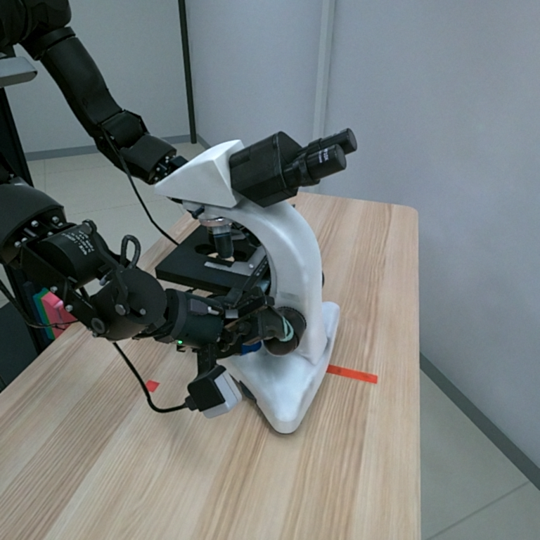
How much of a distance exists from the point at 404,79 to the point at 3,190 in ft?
4.345

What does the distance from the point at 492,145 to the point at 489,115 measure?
3.19 inches

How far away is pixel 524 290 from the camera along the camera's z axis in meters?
1.152

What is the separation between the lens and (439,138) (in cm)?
130.5

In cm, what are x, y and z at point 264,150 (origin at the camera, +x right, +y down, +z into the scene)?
(-0.6, -13.7, 47.6)

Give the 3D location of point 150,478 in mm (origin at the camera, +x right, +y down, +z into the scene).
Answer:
(-149, 260, 520)

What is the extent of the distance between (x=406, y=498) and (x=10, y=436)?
0.522 m

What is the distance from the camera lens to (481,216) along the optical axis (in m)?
1.226

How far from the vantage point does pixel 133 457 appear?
0.542 meters

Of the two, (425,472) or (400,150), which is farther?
(400,150)

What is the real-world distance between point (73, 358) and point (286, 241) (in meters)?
0.420

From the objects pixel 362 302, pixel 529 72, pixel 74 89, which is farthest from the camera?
pixel 529 72

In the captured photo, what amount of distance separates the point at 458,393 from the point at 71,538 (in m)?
1.341

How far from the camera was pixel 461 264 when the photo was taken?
1.336 meters

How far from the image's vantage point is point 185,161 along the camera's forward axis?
0.725 metres

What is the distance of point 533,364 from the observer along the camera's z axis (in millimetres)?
1178

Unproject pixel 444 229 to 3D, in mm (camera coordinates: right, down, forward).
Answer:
(572, -133, 1371)

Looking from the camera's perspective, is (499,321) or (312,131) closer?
(499,321)

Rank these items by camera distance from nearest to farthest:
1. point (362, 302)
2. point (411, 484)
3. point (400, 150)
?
1. point (411, 484)
2. point (362, 302)
3. point (400, 150)

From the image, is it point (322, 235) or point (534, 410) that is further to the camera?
point (534, 410)

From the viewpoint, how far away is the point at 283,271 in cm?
53.9

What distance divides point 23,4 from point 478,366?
4.804 feet

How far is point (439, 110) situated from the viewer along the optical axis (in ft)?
4.202
